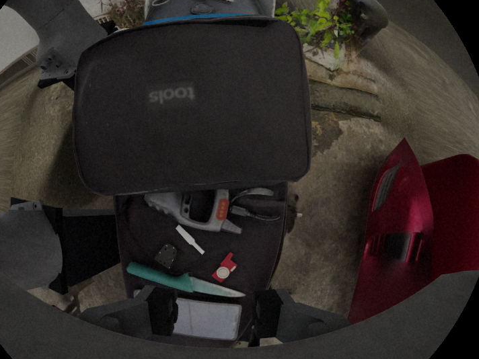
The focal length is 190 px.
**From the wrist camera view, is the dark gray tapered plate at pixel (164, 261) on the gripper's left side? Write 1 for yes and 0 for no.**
1

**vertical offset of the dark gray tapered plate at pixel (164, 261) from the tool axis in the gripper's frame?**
43 mm down

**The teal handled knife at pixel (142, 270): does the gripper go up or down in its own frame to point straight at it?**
down

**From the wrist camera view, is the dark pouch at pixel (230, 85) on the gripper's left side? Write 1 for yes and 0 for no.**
0

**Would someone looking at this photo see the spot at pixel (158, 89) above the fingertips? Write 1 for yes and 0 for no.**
1

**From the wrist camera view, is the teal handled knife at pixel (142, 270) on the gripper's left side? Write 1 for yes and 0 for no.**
1

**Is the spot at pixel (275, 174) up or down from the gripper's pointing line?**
up

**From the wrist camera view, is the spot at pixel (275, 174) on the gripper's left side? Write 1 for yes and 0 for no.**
0

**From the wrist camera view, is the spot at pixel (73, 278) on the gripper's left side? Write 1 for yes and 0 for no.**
1

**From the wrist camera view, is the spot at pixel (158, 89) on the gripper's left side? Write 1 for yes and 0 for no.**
1

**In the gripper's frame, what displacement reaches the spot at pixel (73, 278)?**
281 mm left; 118 mm down; 194 mm forward

